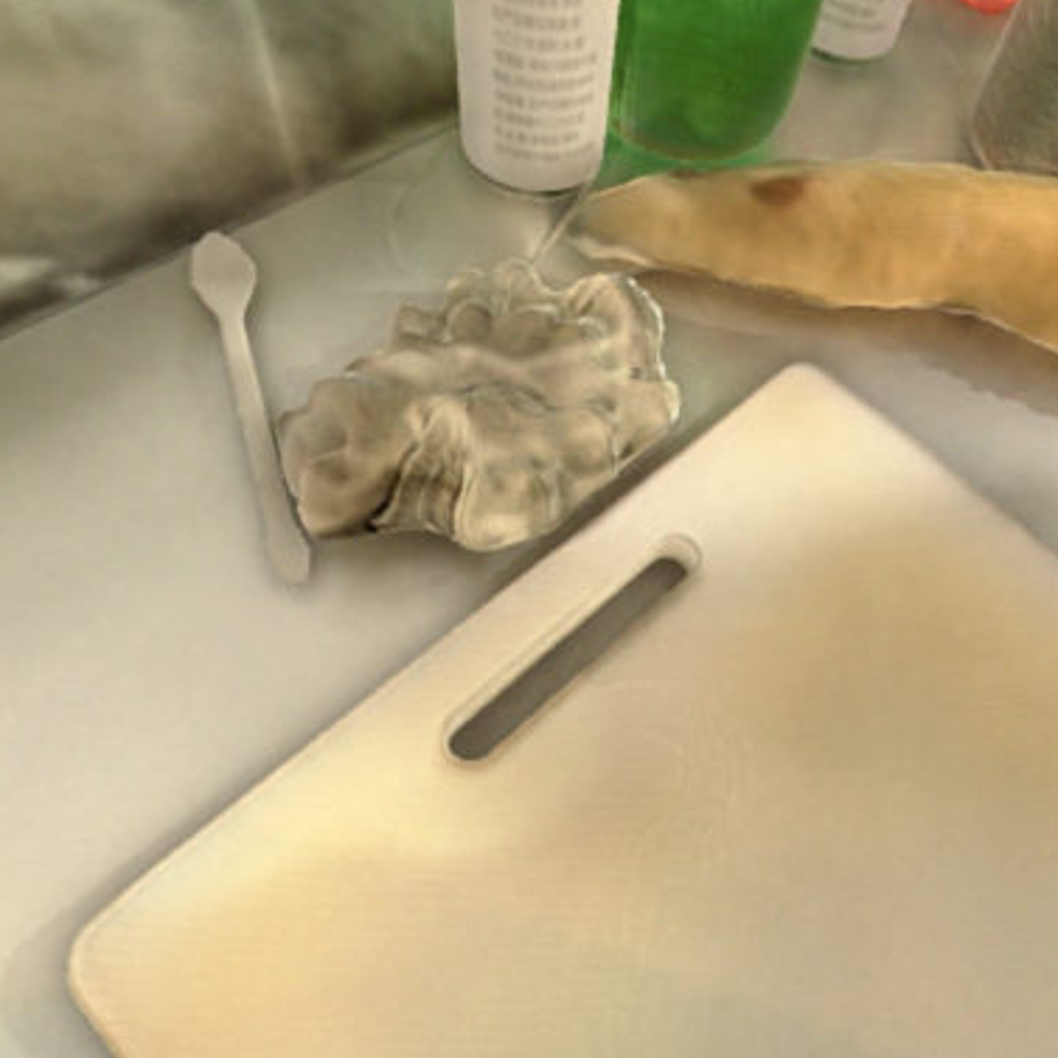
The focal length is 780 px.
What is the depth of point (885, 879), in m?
0.211
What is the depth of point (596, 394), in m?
0.248
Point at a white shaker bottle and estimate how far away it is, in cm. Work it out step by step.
Location: (520, 88)
Edges: (460, 91), (608, 91)
Apparent size = 608 - 460 = 148 px
Actual size ≈ 5.7 cm
Distance = focal length · actual size / apparent size = 780 · 5.7 / 148 = 30.0 cm
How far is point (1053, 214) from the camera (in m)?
0.303
